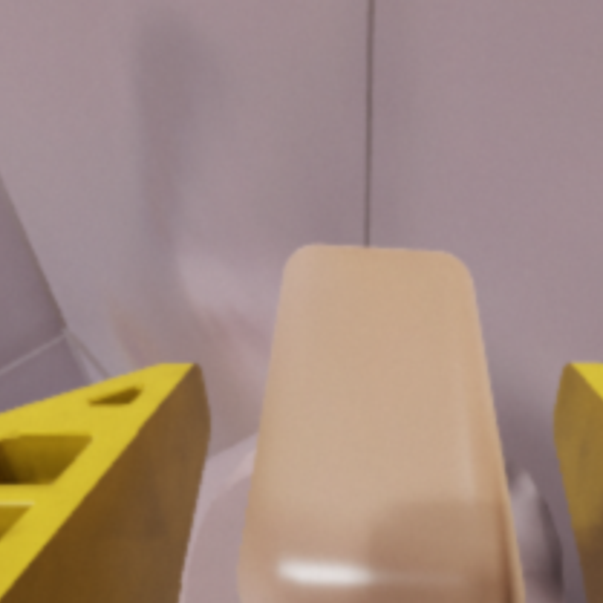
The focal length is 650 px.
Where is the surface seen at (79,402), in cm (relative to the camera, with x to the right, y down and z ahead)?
(-2.5, 1.2, 8.2)

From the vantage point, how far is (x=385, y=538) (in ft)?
0.235

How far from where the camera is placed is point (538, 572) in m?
0.116

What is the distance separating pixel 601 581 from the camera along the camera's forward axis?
7.9cm

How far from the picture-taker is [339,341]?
0.300 ft

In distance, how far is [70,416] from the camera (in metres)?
0.079

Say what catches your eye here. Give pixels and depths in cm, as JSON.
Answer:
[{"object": "soap bar", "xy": [411, 520], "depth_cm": 7.3}]

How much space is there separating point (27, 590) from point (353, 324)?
5.1cm

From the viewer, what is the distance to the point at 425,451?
0.257 feet

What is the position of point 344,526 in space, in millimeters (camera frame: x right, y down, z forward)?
(6, 25, 73)

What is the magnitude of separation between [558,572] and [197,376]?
0.074 meters

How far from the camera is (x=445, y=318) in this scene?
9.3 cm

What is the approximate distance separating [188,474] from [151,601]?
0.016 metres

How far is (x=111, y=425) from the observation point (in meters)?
0.076
